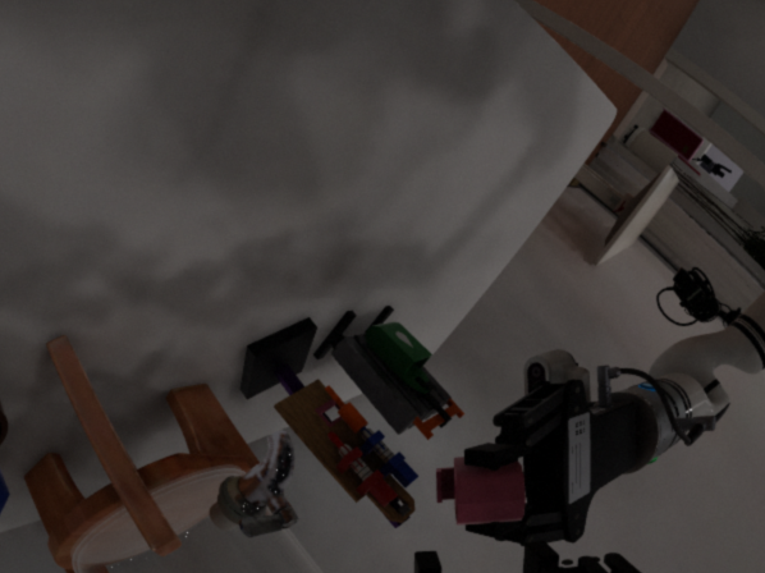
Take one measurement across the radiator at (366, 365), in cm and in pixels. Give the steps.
Physical size ≈ 15.1 cm
Edge pixels: (330, 331), (434, 427)
Size in pixels = √((434 − 330)² + (427 − 331)²) = 142 px
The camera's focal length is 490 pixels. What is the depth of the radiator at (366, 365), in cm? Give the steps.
Distance from the camera = focal length × physical size ÷ size in pixels = 490 × 15.1 ÷ 142 = 52.1 cm
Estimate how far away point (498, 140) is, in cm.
46.6
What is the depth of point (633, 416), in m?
0.273
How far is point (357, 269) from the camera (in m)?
0.465
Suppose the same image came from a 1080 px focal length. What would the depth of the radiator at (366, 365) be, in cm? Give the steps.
Distance from the camera = focal length × physical size ÷ size in pixels = 1080 × 15.1 ÷ 142 = 114.8 cm
